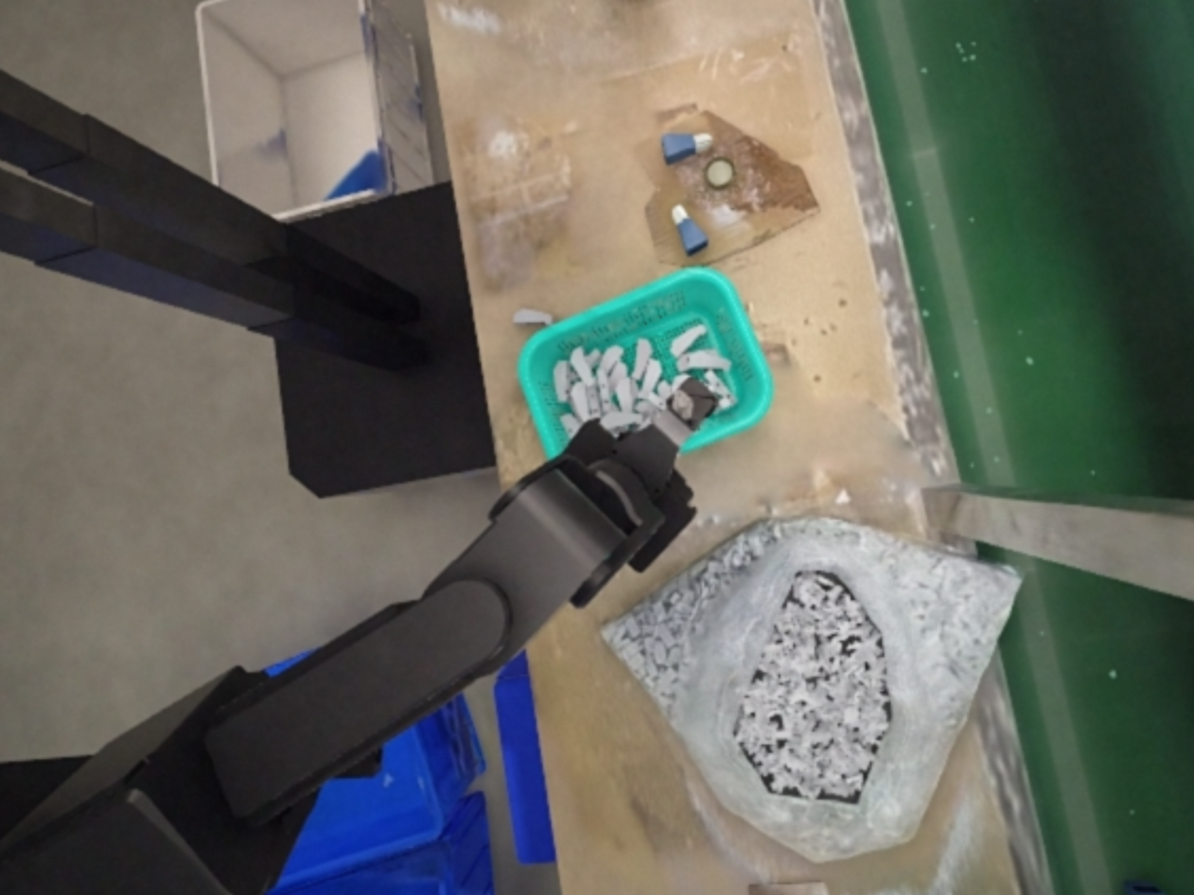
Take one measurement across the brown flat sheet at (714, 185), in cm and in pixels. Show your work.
True size ~ 14.8 cm
Endpoints: (646, 220), (780, 153)
Size in pixels = sqrt((780 - 646)**2 + (220 - 153)**2) = 150 px
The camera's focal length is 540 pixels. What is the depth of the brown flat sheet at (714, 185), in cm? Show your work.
Distance from the camera = focal length * true size / size in pixels = 540 * 14.8 / 150 = 53.3 cm
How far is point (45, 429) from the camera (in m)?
1.53
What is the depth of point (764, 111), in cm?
55.2
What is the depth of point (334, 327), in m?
0.83
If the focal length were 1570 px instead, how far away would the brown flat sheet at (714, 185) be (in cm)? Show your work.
Distance from the camera = focal length * true size / size in pixels = 1570 * 14.8 / 150 = 154.9 cm
